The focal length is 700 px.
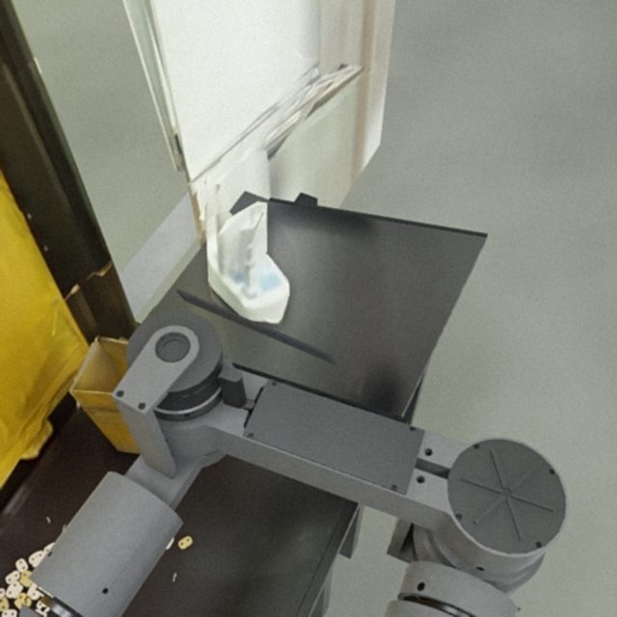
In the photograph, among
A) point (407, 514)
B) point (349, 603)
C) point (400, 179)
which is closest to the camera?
point (407, 514)

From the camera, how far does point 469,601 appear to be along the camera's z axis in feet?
1.574

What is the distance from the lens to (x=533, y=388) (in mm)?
1823

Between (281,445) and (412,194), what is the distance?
1.819m

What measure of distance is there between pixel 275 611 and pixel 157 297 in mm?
1288

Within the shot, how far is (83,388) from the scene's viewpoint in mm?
821

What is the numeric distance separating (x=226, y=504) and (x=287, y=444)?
1.472 feet

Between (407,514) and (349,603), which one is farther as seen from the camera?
(349,603)

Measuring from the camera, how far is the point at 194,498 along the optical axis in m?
0.903

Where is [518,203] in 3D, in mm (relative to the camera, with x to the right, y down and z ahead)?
(660, -329, 2189)

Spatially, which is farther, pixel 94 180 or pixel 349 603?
pixel 94 180

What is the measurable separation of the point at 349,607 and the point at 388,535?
18.3 centimetres

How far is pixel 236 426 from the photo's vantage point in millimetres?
498

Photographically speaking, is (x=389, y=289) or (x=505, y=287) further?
(x=505, y=287)

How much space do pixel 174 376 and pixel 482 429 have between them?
1.423 metres

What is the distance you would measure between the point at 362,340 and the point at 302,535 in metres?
0.303

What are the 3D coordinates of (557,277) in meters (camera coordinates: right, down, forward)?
(0.726, -0.091, 2.027)

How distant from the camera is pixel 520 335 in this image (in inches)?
75.34

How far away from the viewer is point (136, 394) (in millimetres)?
455

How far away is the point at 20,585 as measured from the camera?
2.752 feet

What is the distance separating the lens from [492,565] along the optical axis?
1.542 ft

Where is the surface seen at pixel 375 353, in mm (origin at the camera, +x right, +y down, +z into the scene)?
(99, 66, 1031)

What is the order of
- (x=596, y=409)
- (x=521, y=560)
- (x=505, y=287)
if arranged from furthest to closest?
(x=505, y=287) > (x=596, y=409) > (x=521, y=560)
